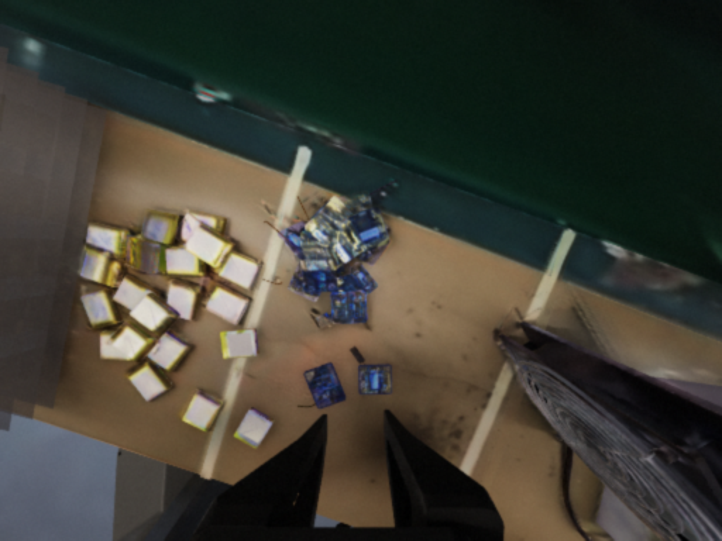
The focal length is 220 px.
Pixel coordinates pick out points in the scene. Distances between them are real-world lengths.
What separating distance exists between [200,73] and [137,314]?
220 mm

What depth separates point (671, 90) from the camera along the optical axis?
7.54 inches

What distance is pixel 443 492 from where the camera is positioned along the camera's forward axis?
6.0cm

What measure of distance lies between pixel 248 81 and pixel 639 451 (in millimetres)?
356

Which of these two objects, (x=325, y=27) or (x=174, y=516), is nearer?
(x=325, y=27)

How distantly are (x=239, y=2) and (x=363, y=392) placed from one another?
0.365 m

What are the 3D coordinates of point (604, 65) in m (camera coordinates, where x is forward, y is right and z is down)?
(0.190, 0.213, -0.180)

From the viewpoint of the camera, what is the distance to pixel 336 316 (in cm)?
19.8

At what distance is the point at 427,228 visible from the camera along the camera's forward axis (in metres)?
0.200

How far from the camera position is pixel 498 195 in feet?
0.652

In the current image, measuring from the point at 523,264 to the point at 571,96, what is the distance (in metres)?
0.153

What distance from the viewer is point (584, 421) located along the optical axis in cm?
13.8

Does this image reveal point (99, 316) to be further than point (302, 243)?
Yes

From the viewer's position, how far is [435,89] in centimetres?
19.2

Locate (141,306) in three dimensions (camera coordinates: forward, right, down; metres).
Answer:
(0.191, -0.193, 0.032)

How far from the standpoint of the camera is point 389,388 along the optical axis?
208mm

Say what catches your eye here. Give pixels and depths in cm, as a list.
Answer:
- white rectangular block [209,410]: 20.7 cm
- blue circuit board [381,375]: 20.6 cm
